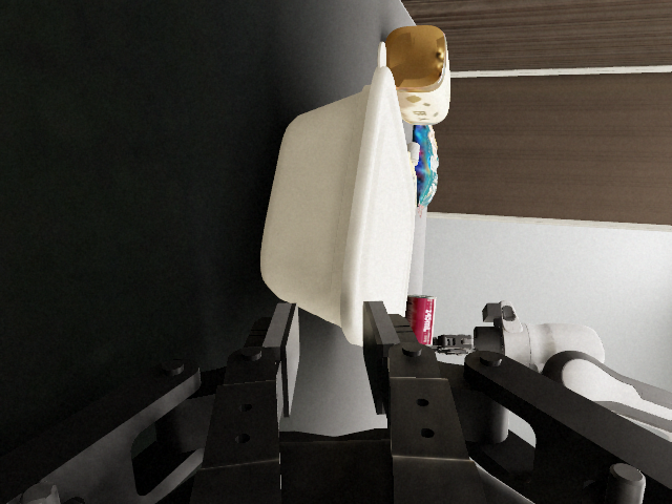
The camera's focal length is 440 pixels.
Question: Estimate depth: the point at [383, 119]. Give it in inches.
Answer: 7.8 inches.

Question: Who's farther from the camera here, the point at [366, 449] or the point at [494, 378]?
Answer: The point at [494, 378].

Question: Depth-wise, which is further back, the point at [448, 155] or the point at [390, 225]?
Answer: The point at [448, 155].

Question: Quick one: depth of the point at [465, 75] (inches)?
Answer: 61.1 inches.

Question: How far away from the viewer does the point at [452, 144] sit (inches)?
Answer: 63.9 inches.

